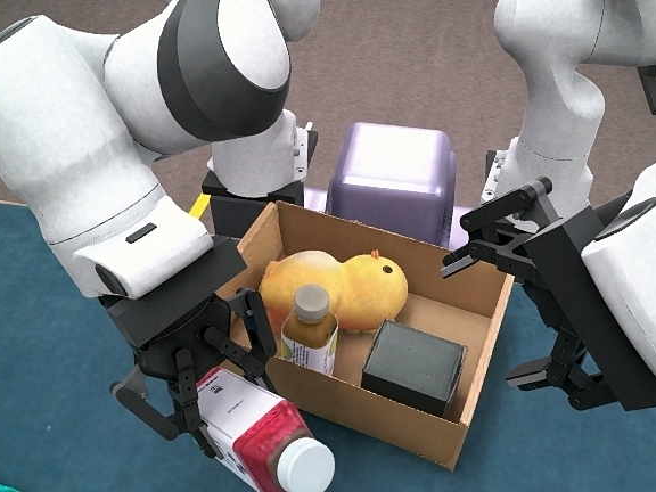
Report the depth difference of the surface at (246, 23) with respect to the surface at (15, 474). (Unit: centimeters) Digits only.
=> -35.6
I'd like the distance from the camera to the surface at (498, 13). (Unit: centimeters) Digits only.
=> 85.5
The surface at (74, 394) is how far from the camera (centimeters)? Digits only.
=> 84.2
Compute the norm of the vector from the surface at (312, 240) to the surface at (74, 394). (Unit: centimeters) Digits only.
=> 39.7
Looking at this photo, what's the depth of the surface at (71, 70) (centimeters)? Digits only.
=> 40.5
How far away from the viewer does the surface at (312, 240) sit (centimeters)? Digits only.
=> 97.4
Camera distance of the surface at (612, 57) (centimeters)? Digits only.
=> 83.7
